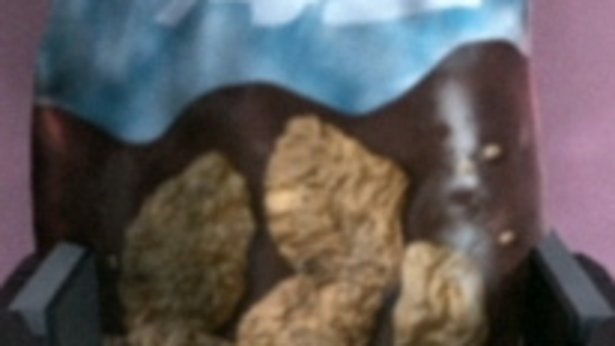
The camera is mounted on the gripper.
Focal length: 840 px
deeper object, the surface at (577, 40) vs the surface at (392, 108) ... the surface at (577, 40)
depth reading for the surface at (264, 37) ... 12 centimetres
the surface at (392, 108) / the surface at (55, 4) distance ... 5 centimetres
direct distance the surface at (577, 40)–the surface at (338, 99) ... 8 centimetres
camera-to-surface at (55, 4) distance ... 13 centimetres
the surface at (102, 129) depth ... 13 centimetres
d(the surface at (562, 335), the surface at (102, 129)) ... 7 centimetres
